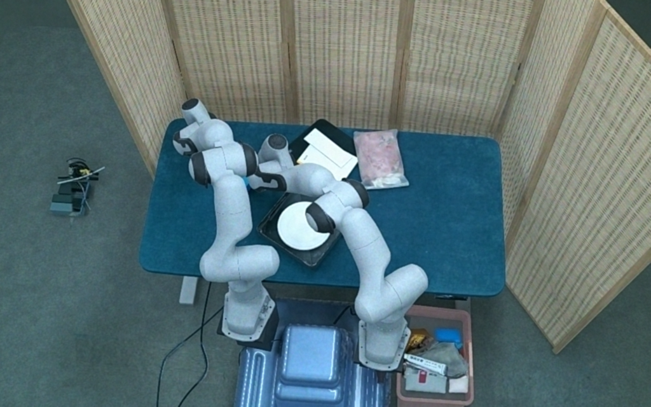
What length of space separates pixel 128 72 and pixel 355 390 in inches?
59.33

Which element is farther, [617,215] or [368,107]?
[368,107]

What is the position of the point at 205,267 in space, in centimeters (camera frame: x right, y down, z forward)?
(-38.1, 20.3, 228.2)

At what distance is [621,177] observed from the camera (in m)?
2.237

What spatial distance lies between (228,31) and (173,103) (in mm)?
441

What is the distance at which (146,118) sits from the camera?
2952 millimetres

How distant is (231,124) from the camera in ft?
9.925

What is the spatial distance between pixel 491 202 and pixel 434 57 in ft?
2.233

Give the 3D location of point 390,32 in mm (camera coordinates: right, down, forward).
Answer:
(270, -711, 2975)

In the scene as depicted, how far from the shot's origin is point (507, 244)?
318.8 centimetres

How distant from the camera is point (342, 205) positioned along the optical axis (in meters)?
2.240

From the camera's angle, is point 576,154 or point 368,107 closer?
point 576,154

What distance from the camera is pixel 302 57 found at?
315.9 centimetres

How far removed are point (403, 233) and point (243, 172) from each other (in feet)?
2.547

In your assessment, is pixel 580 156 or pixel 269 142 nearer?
pixel 580 156

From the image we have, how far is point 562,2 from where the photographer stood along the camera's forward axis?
93.41 inches

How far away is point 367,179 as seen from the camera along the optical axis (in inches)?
112.97
